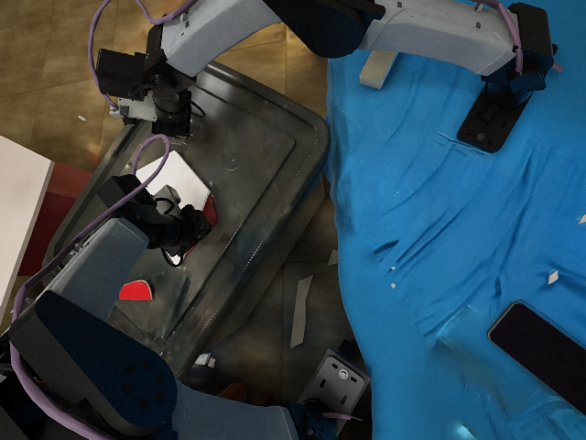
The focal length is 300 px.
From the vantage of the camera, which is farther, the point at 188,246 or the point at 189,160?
the point at 189,160

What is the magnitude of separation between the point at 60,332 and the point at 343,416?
41.4cm

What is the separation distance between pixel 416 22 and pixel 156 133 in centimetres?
46.4

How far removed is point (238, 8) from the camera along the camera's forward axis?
0.326m

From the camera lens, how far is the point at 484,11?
0.364 m

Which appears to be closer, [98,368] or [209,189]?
[98,368]

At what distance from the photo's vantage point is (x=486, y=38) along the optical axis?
0.360 m

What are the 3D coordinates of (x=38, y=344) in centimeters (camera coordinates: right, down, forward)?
(-16.4, 8.0, 19.6)

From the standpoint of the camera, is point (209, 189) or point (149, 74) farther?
point (209, 189)

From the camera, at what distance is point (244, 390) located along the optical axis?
3.341ft

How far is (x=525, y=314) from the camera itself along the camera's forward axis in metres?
0.453

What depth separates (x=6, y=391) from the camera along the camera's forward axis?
0.224 m

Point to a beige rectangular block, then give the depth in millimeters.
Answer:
[379, 73], 561 millimeters

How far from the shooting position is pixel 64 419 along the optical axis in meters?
0.188

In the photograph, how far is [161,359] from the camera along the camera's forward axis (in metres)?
0.255

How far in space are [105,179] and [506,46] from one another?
2.838 ft

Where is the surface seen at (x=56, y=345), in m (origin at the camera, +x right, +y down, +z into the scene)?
(-0.152, 0.080, 0.195)

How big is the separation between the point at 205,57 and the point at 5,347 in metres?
0.368

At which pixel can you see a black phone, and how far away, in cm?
(534,341), 44.4 cm
